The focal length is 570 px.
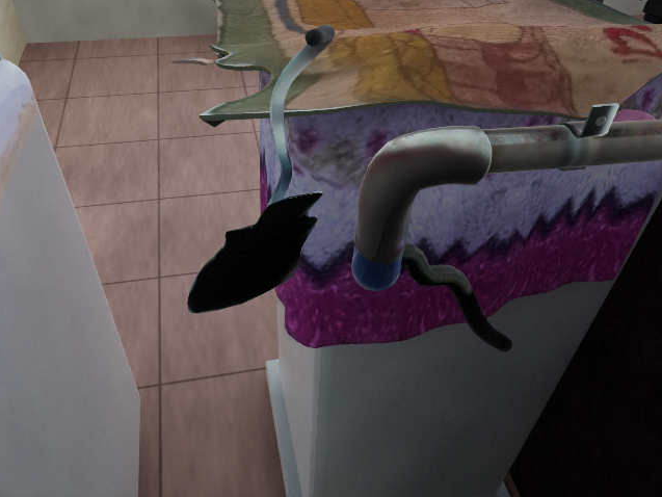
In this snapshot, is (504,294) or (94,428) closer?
(504,294)

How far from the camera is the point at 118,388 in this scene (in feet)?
3.866

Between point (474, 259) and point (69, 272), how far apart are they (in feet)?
2.114

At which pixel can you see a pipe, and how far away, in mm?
(600, 137), 329 mm

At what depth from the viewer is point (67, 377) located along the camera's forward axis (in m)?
0.833

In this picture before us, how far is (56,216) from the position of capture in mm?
886

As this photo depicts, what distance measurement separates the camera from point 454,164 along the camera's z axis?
30.7 centimetres

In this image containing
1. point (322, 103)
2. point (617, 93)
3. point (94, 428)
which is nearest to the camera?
point (322, 103)

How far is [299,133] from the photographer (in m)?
0.464

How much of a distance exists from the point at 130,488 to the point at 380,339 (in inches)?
31.44

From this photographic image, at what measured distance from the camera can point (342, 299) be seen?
0.599 metres

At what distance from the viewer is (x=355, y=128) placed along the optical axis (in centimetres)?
45.7

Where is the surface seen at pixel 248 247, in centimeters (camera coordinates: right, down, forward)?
(-5.0, 0.0, 34.9)

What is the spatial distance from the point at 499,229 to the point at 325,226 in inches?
7.80

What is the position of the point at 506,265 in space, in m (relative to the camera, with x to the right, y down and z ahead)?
(0.200, 0.020, 0.650)

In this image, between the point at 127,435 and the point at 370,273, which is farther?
the point at 127,435

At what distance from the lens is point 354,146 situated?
46.8 cm

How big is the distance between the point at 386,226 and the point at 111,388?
950 millimetres
